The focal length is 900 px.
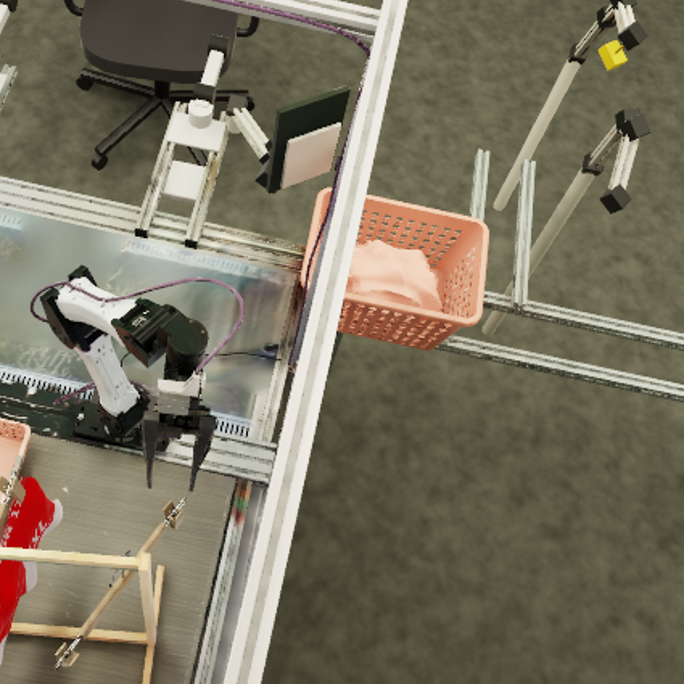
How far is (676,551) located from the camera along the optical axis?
277.1 cm

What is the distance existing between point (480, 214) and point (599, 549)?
1133mm

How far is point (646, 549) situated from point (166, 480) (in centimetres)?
160.8

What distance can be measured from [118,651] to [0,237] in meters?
0.967

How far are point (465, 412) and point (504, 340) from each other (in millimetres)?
311

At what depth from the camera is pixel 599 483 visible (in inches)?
111.63

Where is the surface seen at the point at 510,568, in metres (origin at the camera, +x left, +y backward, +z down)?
(-0.490, -2.657, 0.660)

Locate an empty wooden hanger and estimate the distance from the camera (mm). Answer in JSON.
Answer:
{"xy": [63, 660], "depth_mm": 1195}

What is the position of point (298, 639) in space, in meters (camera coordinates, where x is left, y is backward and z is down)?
(0.119, -2.458, 0.813)

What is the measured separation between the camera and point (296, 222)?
3118mm

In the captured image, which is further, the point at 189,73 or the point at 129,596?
the point at 189,73

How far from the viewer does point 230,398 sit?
193.3 centimetres

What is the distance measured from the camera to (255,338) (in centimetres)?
201.2

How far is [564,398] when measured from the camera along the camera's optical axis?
2.960 m

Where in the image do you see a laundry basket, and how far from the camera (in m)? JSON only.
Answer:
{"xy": [473, 232], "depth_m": 2.039}

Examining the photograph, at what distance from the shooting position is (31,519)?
4.486 ft

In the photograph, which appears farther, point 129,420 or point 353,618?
point 353,618

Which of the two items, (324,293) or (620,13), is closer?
(324,293)

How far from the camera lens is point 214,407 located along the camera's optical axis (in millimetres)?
1916
